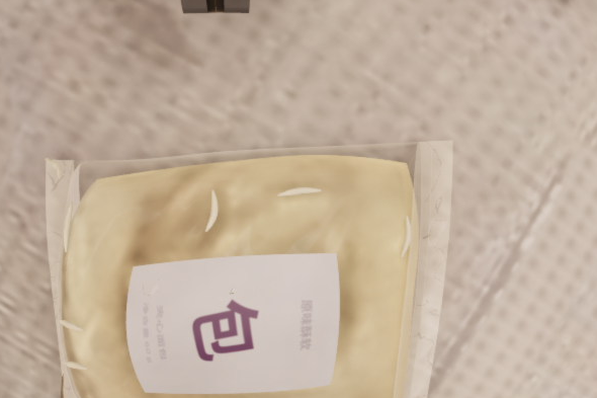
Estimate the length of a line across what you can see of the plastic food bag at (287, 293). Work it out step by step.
Physical size ≈ 13.1 cm
Edge pixels: (52, 298), (443, 291)
Apparent size = √((443 − 52)² + (298 − 291)²) = 391 px
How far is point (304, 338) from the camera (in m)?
0.153
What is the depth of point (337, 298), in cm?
15.3
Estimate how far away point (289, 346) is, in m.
0.154
